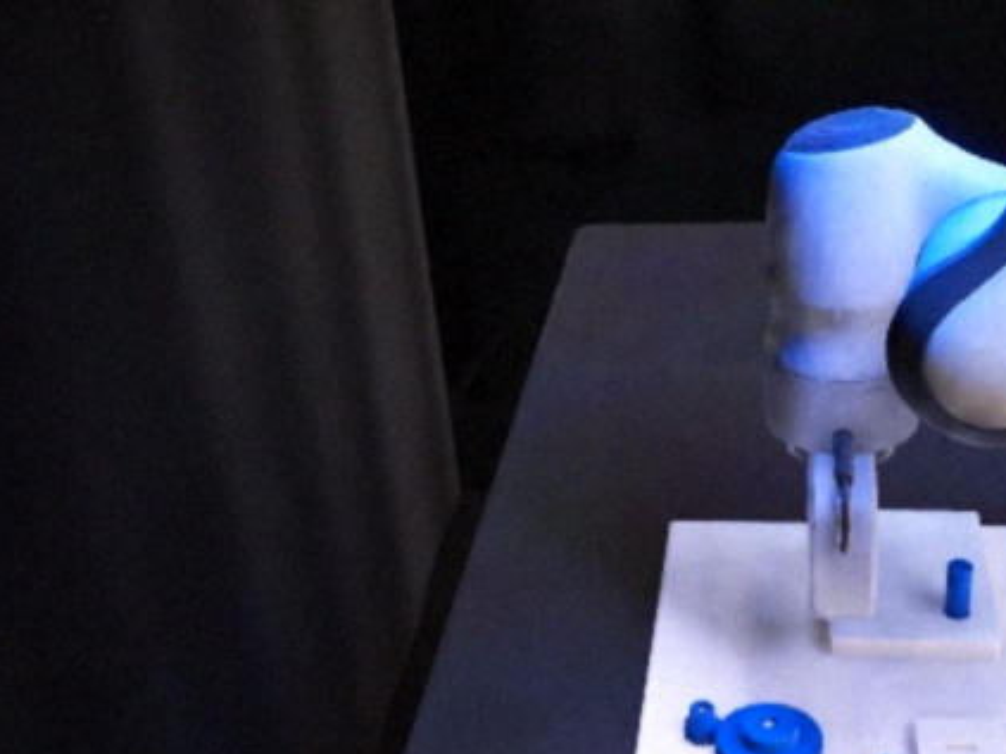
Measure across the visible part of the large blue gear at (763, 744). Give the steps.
Real size ≈ 6.0 cm
Edges: (716, 744), (822, 744)
Apparent size = 822 − 716 = 106 px
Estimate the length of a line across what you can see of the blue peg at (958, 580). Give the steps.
Real size ≈ 4.0 cm
Edges: (956, 620), (960, 559)
Apparent size = √((960 − 956)² + (620 − 559)²) = 61 px
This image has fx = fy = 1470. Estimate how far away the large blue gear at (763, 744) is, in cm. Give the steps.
Depth = focal length × real size ÷ apparent size = 1470 × 6.0 ÷ 106 = 83.2 cm
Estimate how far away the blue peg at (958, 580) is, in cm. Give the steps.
Depth = focal length × real size ÷ apparent size = 1470 × 4.0 ÷ 61 = 96.4 cm
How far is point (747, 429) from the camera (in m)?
1.197
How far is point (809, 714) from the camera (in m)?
0.864
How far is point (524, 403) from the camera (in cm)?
125.6
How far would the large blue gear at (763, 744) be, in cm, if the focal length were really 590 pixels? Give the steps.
Depth = focal length × real size ÷ apparent size = 590 × 6.0 ÷ 106 = 33.4 cm
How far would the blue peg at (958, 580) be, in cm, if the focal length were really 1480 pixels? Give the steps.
Depth = focal length × real size ÷ apparent size = 1480 × 4.0 ÷ 61 = 97.0 cm
